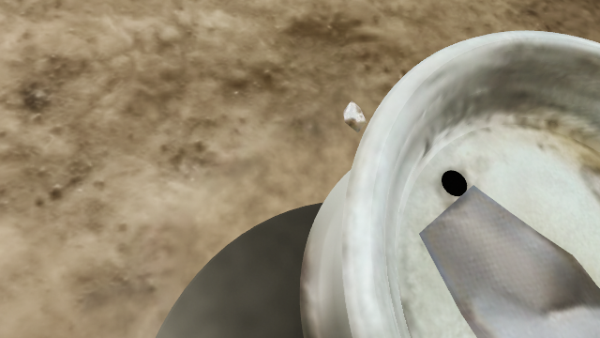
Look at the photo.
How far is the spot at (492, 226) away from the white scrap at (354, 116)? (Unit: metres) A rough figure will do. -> I get 0.37 m.
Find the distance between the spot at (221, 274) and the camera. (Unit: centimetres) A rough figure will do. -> Around 20 cm.
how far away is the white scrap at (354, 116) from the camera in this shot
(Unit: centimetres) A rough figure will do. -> Somewhere near 53 cm.
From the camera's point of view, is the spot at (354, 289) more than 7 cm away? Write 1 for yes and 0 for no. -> 1
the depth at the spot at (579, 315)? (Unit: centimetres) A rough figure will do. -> It's about 15 cm away.
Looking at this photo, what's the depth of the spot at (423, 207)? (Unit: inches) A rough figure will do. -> Depth: 6 in.
